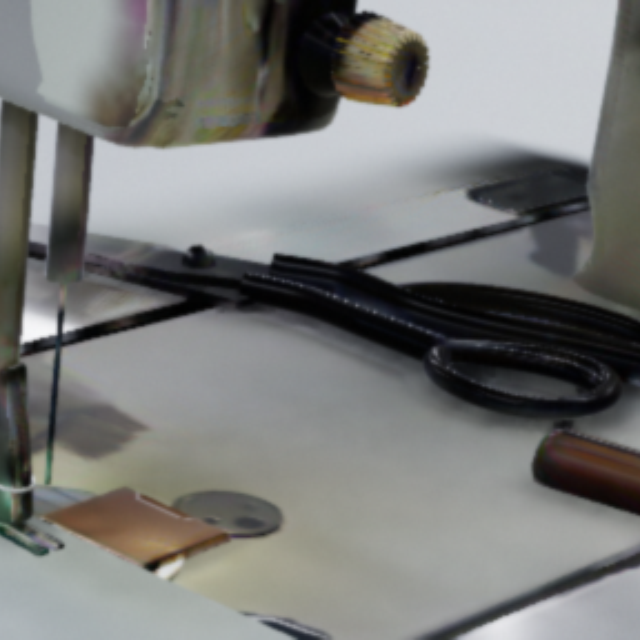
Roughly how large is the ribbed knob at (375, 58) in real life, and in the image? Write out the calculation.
True size: about 2.0 cm
Endpoints: (333, 50), (426, 69)
Size in pixels = sqrt((426 - 333)^2 + (69 - 50)^2) = 95 px
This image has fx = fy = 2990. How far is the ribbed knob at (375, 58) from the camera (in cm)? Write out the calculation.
Depth = focal length * true size / size in pixels = 2990 * 2.0 / 95 = 62.9 cm
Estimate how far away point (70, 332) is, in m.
0.806
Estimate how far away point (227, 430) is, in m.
0.747
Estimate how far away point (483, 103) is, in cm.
108.5
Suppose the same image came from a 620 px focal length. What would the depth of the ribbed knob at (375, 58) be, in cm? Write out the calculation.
Depth = focal length * true size / size in pixels = 620 * 2.0 / 95 = 13.1 cm
